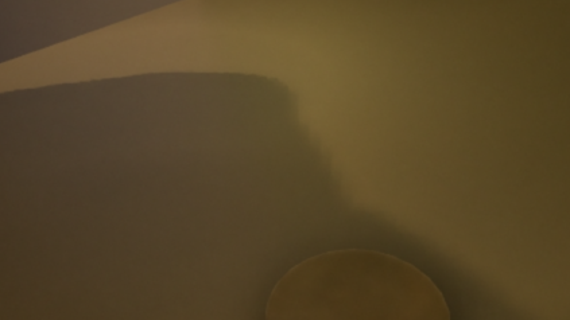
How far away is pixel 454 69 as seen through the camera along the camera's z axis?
0.264 meters

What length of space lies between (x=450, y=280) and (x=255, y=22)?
1.164 ft

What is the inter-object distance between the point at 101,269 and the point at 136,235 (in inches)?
0.65

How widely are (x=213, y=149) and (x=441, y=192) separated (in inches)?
3.81

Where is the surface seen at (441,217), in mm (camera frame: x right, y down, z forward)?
(47, 17, 144)

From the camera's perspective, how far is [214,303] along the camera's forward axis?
0.124 metres

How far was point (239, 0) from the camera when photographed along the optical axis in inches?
21.53

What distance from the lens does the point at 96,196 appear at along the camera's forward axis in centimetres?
18.3

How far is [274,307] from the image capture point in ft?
0.334

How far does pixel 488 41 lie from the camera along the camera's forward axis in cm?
30.5

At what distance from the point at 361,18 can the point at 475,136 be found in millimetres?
240

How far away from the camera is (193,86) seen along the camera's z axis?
0.288 meters

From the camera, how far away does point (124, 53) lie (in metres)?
0.382

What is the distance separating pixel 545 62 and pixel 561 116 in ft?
0.246

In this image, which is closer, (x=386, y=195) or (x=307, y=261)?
(x=307, y=261)

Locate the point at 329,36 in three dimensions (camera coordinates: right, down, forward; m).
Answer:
(0.033, -0.090, 0.359)

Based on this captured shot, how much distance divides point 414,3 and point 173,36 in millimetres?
212

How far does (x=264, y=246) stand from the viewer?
0.468 ft

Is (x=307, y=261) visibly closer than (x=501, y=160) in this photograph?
Yes

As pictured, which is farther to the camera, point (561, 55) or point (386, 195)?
point (561, 55)

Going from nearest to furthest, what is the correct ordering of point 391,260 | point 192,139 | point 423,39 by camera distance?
1. point 391,260
2. point 192,139
3. point 423,39

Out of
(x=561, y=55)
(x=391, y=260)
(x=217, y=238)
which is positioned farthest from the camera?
(x=561, y=55)

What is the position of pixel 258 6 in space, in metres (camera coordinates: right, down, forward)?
(-0.026, -0.156, 0.505)
